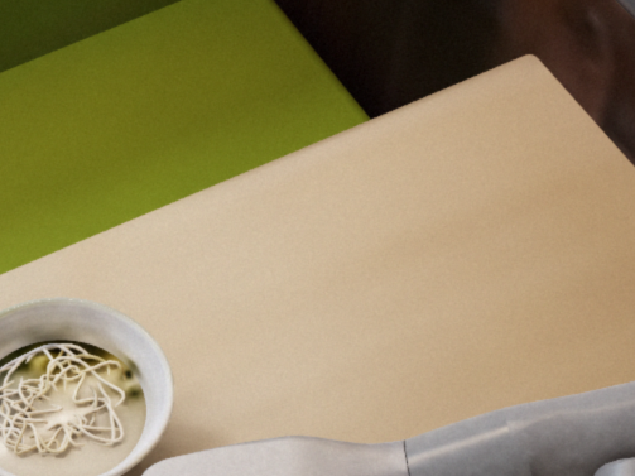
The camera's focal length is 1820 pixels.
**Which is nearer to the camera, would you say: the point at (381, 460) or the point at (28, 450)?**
the point at (381, 460)

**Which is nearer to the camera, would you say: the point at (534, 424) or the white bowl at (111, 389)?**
the point at (534, 424)

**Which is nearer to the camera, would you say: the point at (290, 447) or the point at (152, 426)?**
the point at (290, 447)

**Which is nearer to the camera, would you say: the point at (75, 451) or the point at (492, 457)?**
the point at (492, 457)

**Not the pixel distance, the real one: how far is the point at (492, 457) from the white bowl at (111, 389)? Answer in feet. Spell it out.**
two feet

